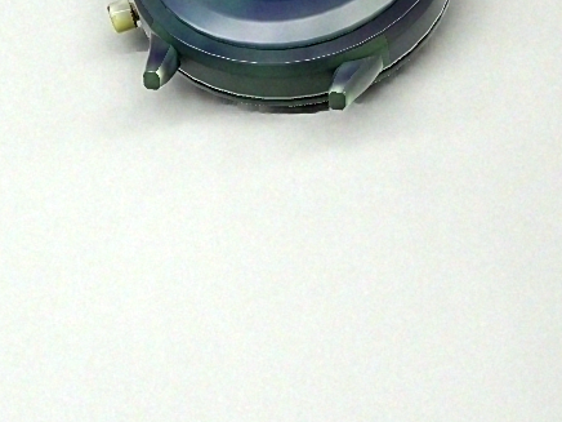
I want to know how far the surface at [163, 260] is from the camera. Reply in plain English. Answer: Estimated at 259 millimetres.
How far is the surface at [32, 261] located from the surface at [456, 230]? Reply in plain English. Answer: Around 62 millimetres, point to point.
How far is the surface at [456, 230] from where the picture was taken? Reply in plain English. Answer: Roughly 256 millimetres from the viewpoint.
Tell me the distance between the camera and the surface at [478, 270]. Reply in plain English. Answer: It's 252 millimetres away.
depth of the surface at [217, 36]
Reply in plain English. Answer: Maybe 263 millimetres.
